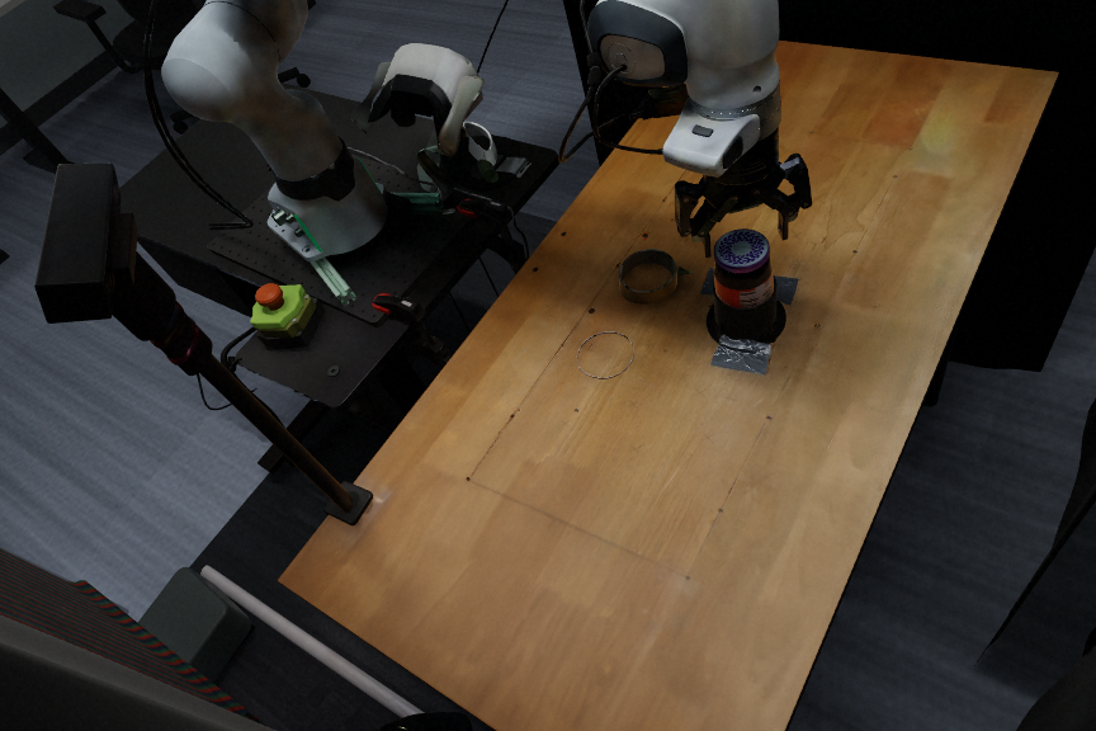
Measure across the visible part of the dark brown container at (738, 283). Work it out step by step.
Actual span ≈ 7.0 cm
Opposite edges: (715, 286), (773, 281)
Span in pixels = √((773 - 715)² + (286 - 281)²) = 58 px
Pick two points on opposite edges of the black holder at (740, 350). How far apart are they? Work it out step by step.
Actual span ≈ 10.3 cm
Opposite edges: (708, 314), (784, 327)
Span in pixels = √((784 - 708)² + (327 - 314)²) = 77 px
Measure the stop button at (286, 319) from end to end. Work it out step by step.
Actual span ≈ 9.9 cm
Opposite edges: (285, 348), (288, 285)
Span in pixels = √((288 - 285)² + (348 - 285)²) = 63 px
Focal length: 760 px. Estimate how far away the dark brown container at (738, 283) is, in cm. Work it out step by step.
Depth = focal length × actual span / span in pixels = 760 × 7.0 / 58 = 91.7 cm
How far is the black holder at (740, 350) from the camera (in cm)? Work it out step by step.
Depth = focal length × actual span / span in pixels = 760 × 10.3 / 77 = 101.7 cm
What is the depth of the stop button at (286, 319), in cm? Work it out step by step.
Depth = focal length × actual span / span in pixels = 760 × 9.9 / 63 = 119.4 cm
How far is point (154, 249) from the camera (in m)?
1.561
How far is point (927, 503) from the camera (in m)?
1.685
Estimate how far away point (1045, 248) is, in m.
1.513
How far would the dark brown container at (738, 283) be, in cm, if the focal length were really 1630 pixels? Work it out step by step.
Depth = focal length × actual span / span in pixels = 1630 × 7.0 / 58 = 196.7 cm
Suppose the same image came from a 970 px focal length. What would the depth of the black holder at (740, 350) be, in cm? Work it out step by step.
Depth = focal length × actual span / span in pixels = 970 × 10.3 / 77 = 129.8 cm
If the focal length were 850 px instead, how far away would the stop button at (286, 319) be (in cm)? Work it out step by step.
Depth = focal length × actual span / span in pixels = 850 × 9.9 / 63 = 133.6 cm
